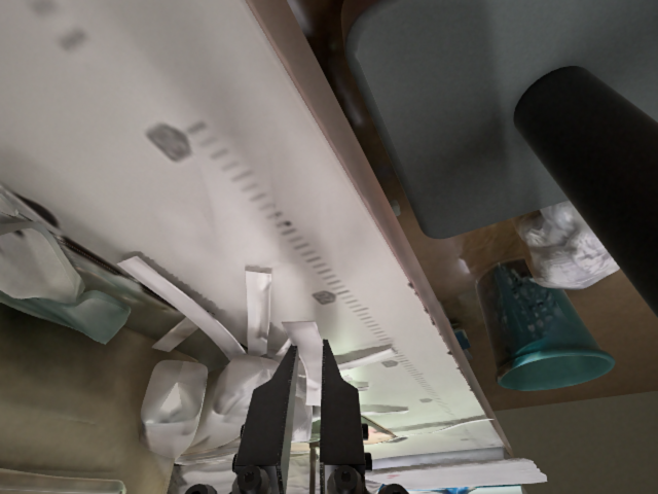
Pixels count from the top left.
From the lens, the pale teal scrap at (82,317) is about 15 cm away.
Between the white fabric panel at (463,479) and the teal bin at (522,313), the nearer to the camera turns out to be the white fabric panel.
The spot at pixel (268,435) and the spot at pixel (507,346) differ in depth, and the closer of them is the spot at pixel (268,435).
In the real scene, the pale teal scrap at (82,317) and the white fabric panel at (463,479) are separated by 72 cm, point to point.
The z-distance from the camera to the spot at pixel (542,7) is 47 cm.
Comparing the spot at pixel (536,244) and the spot at pixel (4,471), the more distant object is the spot at pixel (536,244).
Measured from the camera, the spot at pixel (58,484) is 12 cm away.
The range from the camera to the spot at pixel (490,67) is 53 cm.
